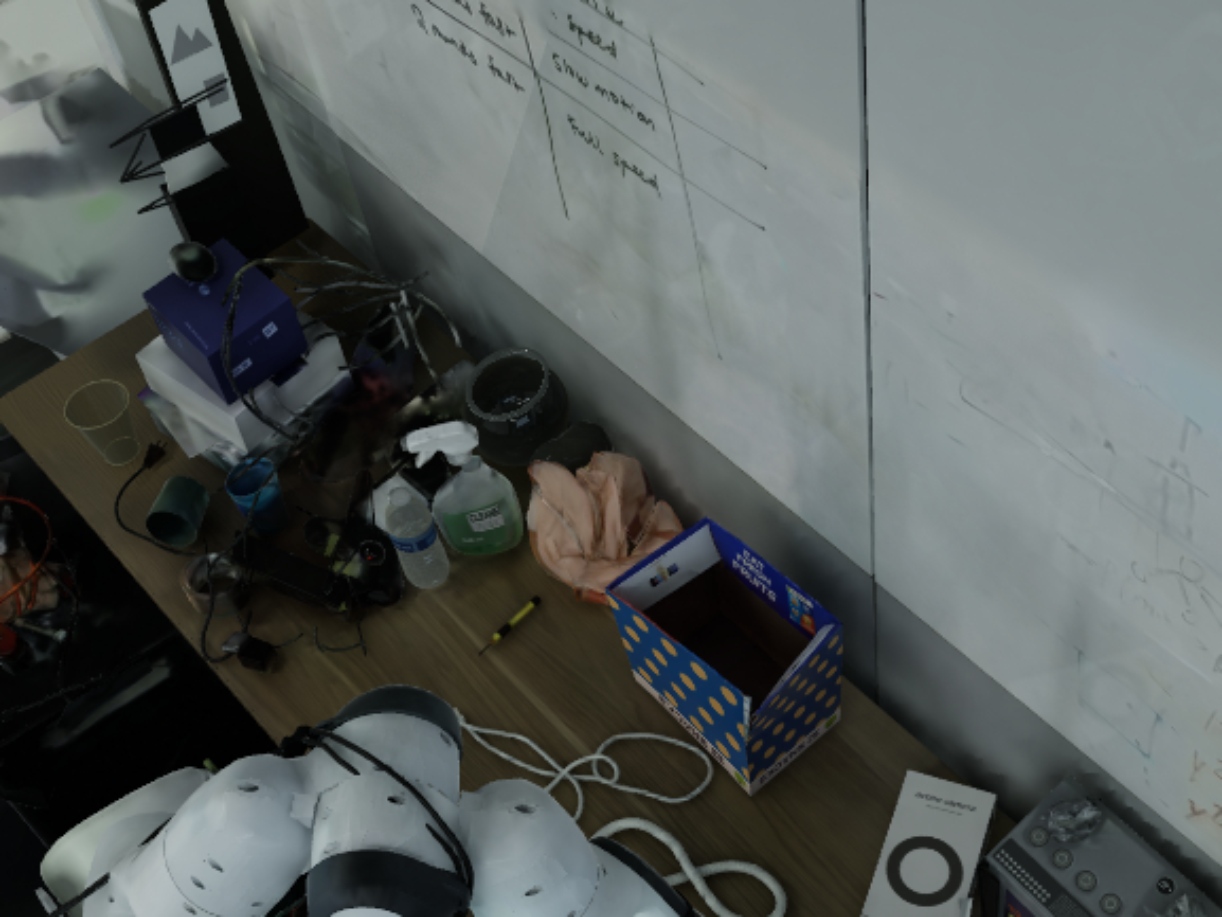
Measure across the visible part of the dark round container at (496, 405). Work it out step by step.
True size ~ 15.5 cm
Edges: (475, 366), (545, 442)
Size in pixels = sqrt((545 - 475)**2 + (442 - 366)**2) = 103 px
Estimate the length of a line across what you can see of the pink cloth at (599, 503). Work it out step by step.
True size ~ 20.7 cm
Edges: (540, 564), (640, 463)
Size in pixels = sqrt((640 - 540)**2 + (564 - 463)**2) = 142 px
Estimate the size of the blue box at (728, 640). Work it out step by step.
True size ~ 32.5 cm
Edges: (646, 557), (821, 735)
Size in pixels = sqrt((821 - 646)**2 + (735 - 557)**2) = 250 px
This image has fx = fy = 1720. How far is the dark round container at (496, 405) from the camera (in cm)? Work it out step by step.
Depth = focal length * true size / size in pixels = 1720 * 15.5 / 103 = 258.8 cm
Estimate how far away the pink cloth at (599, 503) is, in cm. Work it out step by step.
Depth = focal length * true size / size in pixels = 1720 * 20.7 / 142 = 250.7 cm
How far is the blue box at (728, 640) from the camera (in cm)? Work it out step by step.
Depth = focal length * true size / size in pixels = 1720 * 32.5 / 250 = 223.6 cm
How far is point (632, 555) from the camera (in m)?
2.40
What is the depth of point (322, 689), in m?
2.36
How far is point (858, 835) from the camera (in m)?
2.14
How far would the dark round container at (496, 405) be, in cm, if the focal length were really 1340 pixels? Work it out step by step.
Depth = focal length * true size / size in pixels = 1340 * 15.5 / 103 = 201.7 cm
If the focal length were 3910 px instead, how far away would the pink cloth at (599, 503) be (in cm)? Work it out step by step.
Depth = focal length * true size / size in pixels = 3910 * 20.7 / 142 = 570.0 cm
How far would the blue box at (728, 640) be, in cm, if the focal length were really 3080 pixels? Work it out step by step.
Depth = focal length * true size / size in pixels = 3080 * 32.5 / 250 = 400.4 cm
